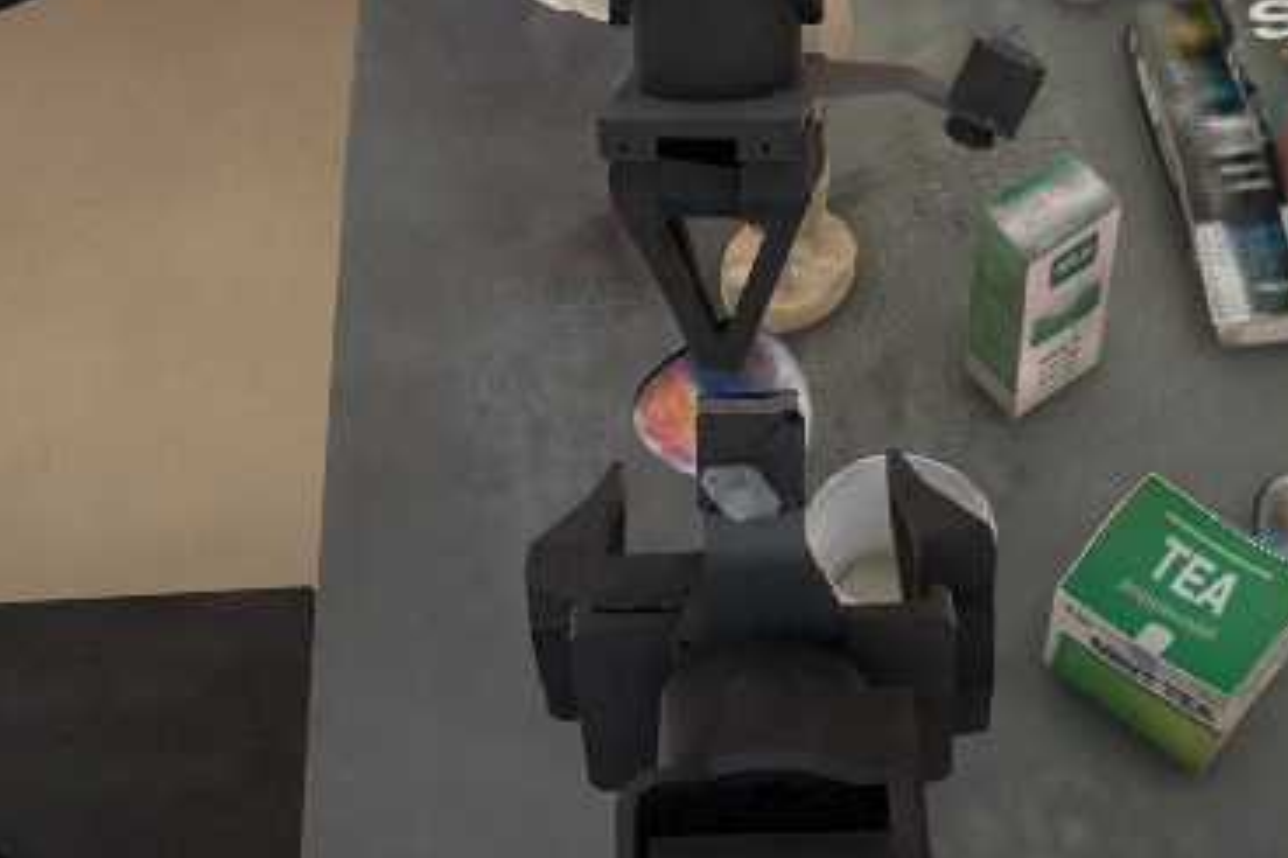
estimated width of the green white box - 9cm.
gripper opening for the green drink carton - 7cm.
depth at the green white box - 76cm.
